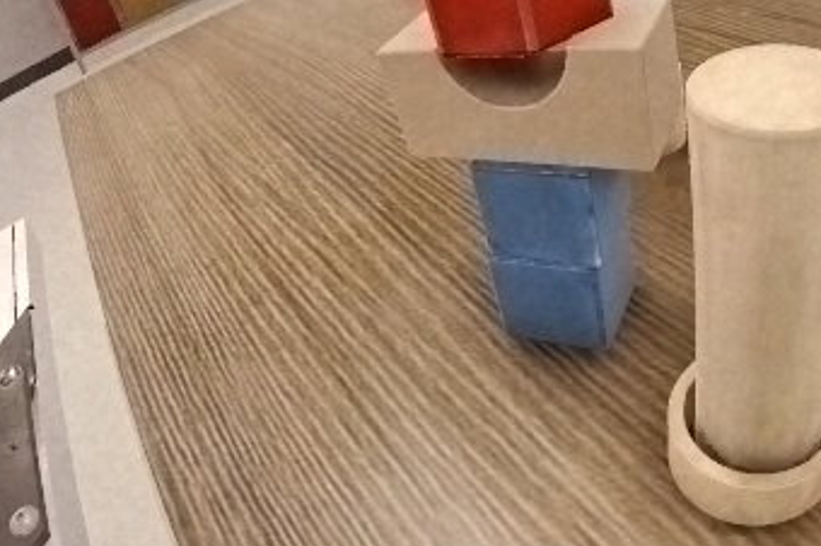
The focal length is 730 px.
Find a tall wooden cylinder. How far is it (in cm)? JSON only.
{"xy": [757, 254], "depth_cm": 10.2}
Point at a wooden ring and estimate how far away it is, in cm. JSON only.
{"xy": [744, 491], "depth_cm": 12.6}
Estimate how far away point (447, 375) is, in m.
0.195
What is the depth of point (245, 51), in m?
0.487
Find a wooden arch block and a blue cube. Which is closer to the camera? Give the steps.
Wooden arch block: pixel (578, 119), depth ≈ 14.7 cm
Blue cube: pixel (520, 221), depth ≈ 17.1 cm
Depths: 14.7 < 17.1
Closer to the camera: wooden arch block
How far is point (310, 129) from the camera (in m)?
0.349
